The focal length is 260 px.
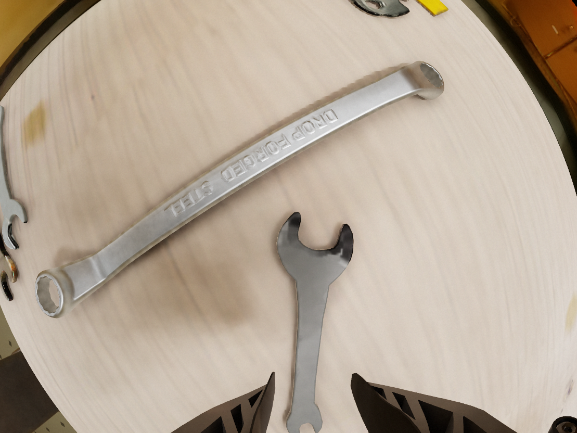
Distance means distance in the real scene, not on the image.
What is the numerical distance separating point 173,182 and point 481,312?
17.8 cm

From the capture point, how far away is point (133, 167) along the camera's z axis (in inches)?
4.21

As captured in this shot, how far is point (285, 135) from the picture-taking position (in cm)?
9.7

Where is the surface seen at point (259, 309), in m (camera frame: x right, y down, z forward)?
(-0.012, 0.040, 0.106)

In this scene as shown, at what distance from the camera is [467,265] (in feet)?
0.367

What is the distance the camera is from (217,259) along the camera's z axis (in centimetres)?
10.6

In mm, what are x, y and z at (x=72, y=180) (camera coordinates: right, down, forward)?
(-119, -21, 105)

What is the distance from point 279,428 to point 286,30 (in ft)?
0.702

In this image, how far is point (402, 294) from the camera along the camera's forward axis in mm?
109

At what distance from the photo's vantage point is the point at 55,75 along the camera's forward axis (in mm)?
108

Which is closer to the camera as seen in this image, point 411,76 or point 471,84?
point 411,76

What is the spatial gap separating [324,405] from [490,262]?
0.120 meters

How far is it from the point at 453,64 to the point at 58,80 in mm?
264

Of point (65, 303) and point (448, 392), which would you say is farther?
point (448, 392)

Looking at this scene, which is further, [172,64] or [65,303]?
[172,64]

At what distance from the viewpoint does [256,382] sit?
0.103 m

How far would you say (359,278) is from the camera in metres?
0.109

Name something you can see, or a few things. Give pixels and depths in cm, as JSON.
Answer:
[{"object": "multi hole flat spanner", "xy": [385, 5], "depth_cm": 11.6}, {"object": "silver ring wrench", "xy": [228, 177], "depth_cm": 9.7}, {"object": "grey open end wrench", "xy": [309, 288], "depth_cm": 10.3}]
